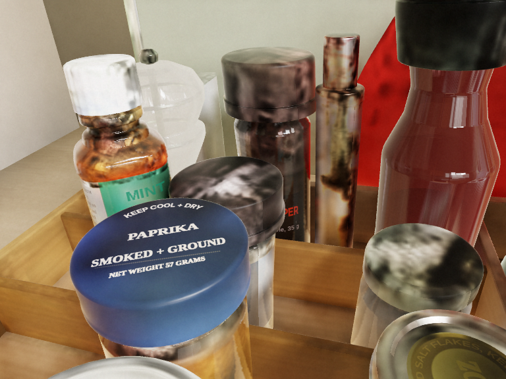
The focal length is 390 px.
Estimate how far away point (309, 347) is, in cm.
15.7
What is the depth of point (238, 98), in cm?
20.1
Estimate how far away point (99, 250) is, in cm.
11.0
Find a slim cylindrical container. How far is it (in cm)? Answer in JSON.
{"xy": [334, 156], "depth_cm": 19.8}
